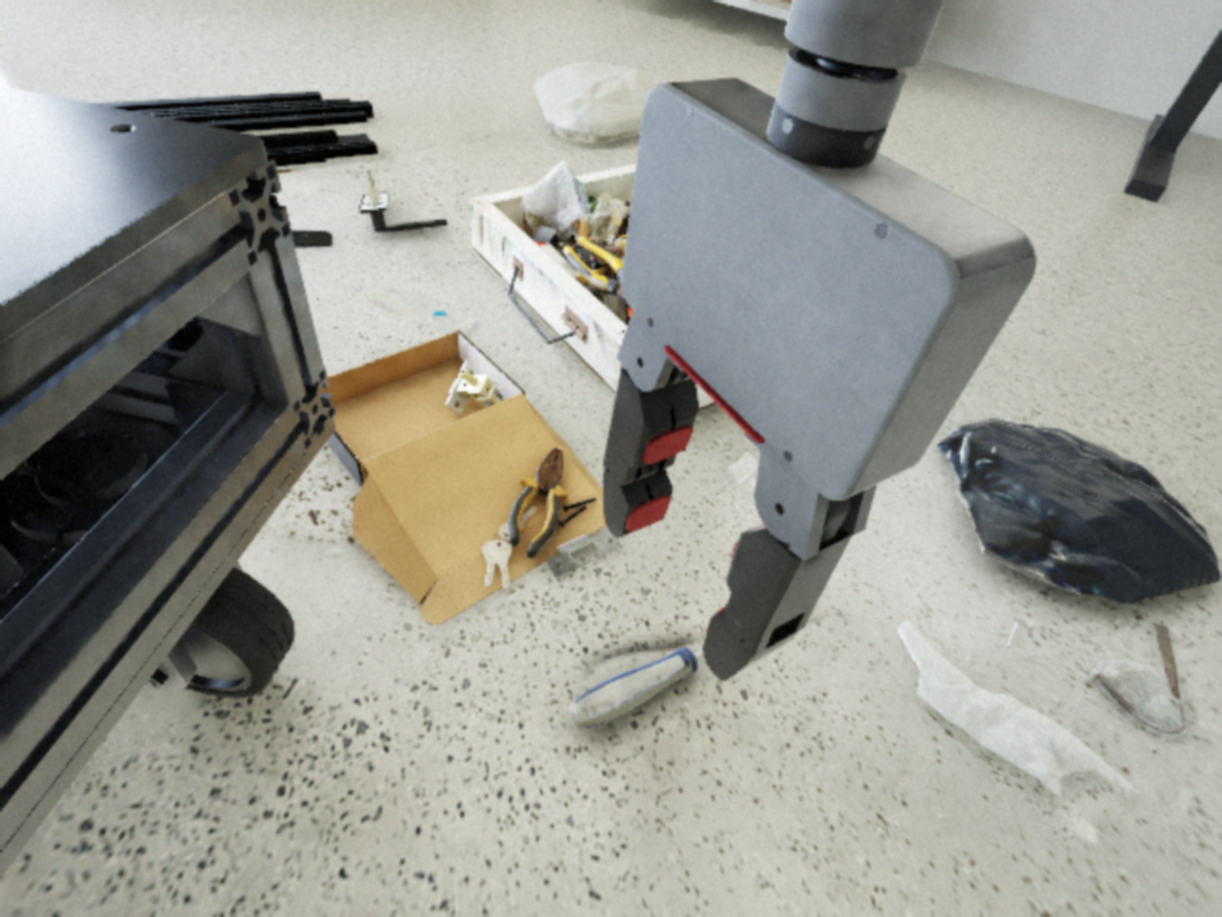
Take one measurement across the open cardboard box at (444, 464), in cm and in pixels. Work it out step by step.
Real size ~ 22.8 cm
Edge pixels: (353, 519), (536, 410)
Size in pixels = sqrt((536 - 353)**2 + (519 - 410)**2) = 213 px
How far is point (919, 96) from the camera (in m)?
1.906
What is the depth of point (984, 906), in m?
0.486
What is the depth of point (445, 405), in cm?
76.6
